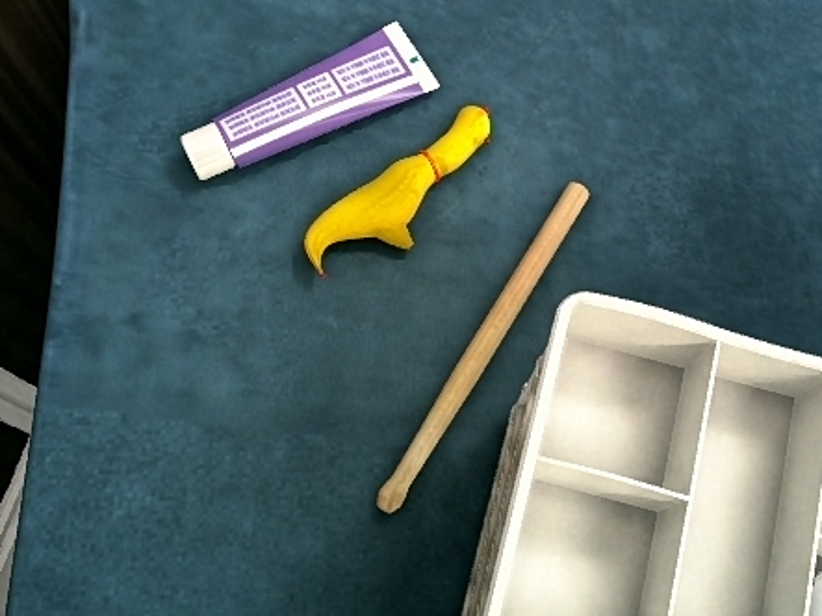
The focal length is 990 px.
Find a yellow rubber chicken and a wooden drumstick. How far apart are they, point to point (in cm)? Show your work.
Yellow rubber chicken: at (396, 186), depth: about 59.4 cm
Wooden drumstick: at (464, 373), depth: about 57.4 cm
Gap across the image: about 11.8 cm
Depth gap = 59.4 - 57.4 = 2.0 cm
Total distance = sqrt(gap across the image^2 + depth gap^2) = sqrt(11.8^2 + 2.0^2) = 12.0 cm
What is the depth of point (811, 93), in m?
0.668
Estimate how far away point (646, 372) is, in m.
0.401
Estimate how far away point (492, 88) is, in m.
0.655
